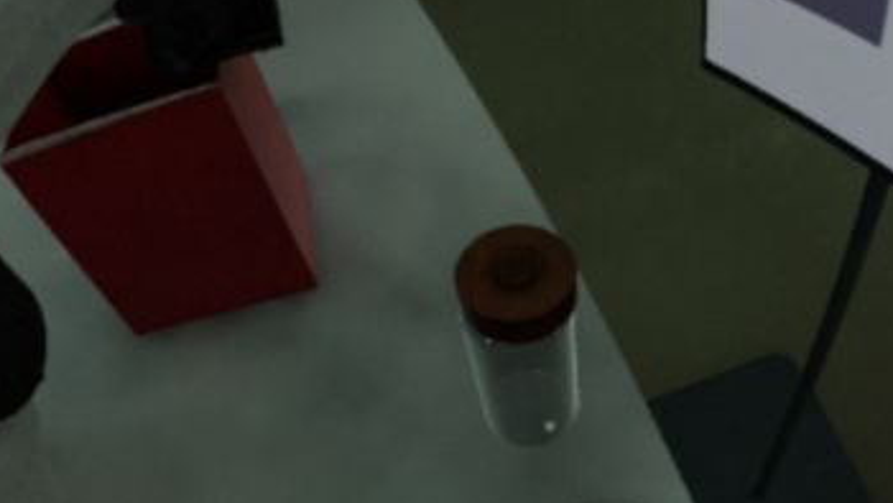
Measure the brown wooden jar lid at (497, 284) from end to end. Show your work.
True size ≈ 7.8 cm
Edges: (454, 284), (575, 284)
Apparent size = 575 − 454 = 121 px
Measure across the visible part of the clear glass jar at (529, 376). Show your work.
True size ≈ 7.5 cm
Edges: (474, 376), (575, 376)
Apparent size = 575 − 474 = 101 px
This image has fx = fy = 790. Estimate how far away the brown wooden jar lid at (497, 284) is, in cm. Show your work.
Depth = focal length × true size / apparent size = 790 × 7.8 / 121 = 50.9 cm
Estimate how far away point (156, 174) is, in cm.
63.2
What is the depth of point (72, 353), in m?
0.821
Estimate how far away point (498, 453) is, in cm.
62.0
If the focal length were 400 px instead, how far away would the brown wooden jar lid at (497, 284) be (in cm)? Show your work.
Depth = focal length × true size / apparent size = 400 × 7.8 / 121 = 25.8 cm
